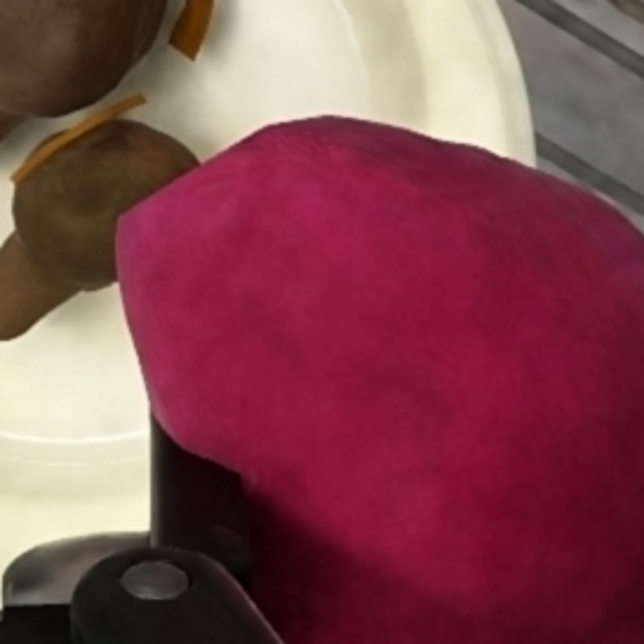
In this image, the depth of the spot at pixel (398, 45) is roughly 0.281 m.
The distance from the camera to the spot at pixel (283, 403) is 0.143 m.
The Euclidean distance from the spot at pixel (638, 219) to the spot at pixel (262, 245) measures 0.642 m.
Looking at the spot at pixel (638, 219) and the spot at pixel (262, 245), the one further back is the spot at pixel (638, 219).
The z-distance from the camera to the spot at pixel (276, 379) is 0.143 m.
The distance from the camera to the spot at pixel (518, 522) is 0.148 m.
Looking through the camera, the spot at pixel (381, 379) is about 0.143 m away.
